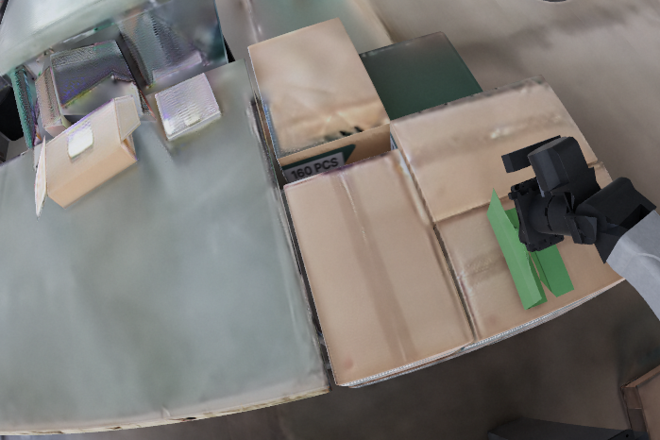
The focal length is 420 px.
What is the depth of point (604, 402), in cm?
111.3
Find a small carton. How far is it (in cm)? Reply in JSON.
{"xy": [94, 154], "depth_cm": 104.3}
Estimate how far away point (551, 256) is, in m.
0.730
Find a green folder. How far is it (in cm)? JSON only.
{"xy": [503, 228], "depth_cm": 69.5}
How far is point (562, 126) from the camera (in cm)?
83.4
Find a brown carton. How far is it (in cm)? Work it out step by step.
Location: (374, 308)
Opposite edges: (310, 288), (440, 246)
Size in pixels = √((440 − 310)² + (288 − 246)²) = 137 px
Actual size ≈ 27.5 cm
Distance from the camera = focal length × actual size ÷ size in pixels = 420 × 27.5 ÷ 137 = 84.3 cm
